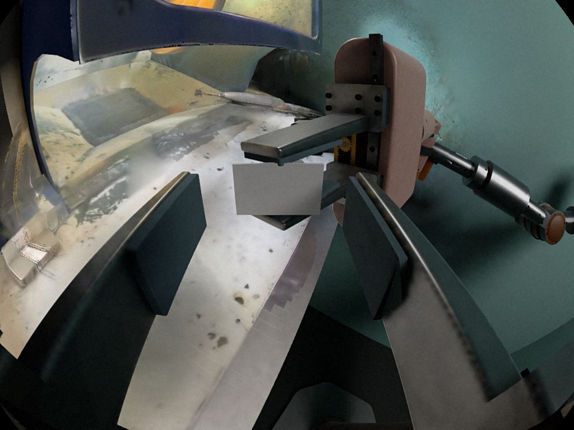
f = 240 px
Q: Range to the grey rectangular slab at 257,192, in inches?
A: About 3.5 inches.
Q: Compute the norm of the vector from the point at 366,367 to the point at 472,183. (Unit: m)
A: It's about 1.029 meters.
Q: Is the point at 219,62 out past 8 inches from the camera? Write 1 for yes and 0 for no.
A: 1
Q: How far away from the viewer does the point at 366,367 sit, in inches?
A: It's 36.7 inches away.
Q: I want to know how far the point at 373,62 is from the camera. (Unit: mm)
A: 111 millimeters.
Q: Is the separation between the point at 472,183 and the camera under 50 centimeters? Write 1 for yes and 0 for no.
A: 1
